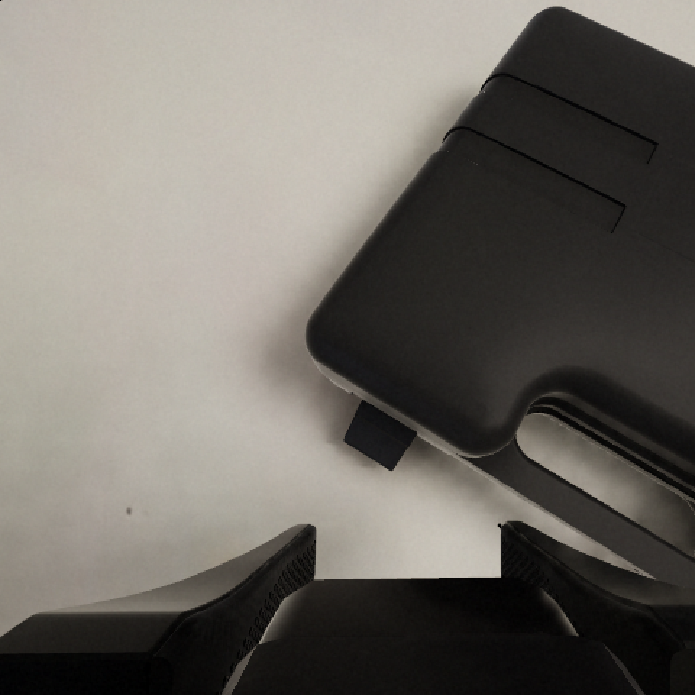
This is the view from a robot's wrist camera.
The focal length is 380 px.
Query: With 2 inches more along my pointing direction, would I still be short of point [206, 215]?
Options: Yes | No
Result: Yes
Query: Is 18 inches more than the distance from the fingertips to point [682, 80]?
Options: No | Yes
Result: Yes
Query: How far do I need to slide sideways to line up with point [206, 215]?
Options: right 4.3 inches | left 4.3 inches
Result: left 4.3 inches
